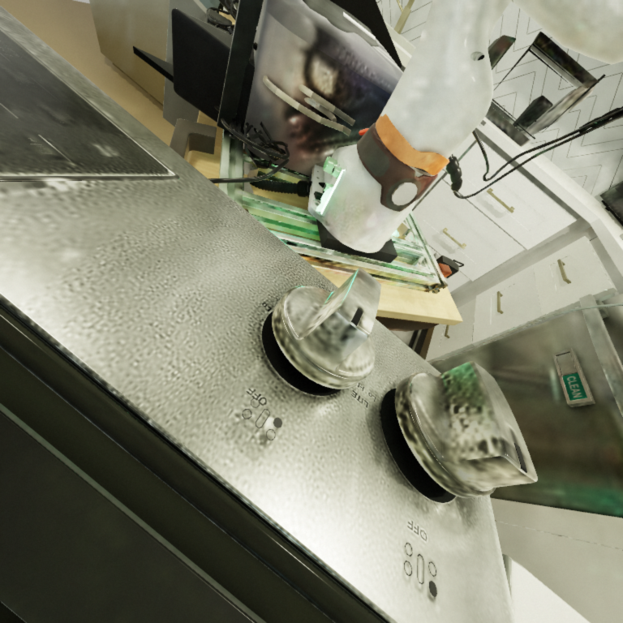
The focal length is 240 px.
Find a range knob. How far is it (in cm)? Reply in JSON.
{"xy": [472, 426], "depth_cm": 8.9}
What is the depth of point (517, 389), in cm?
74.7
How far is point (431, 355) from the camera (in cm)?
126.5
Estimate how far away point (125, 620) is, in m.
0.037
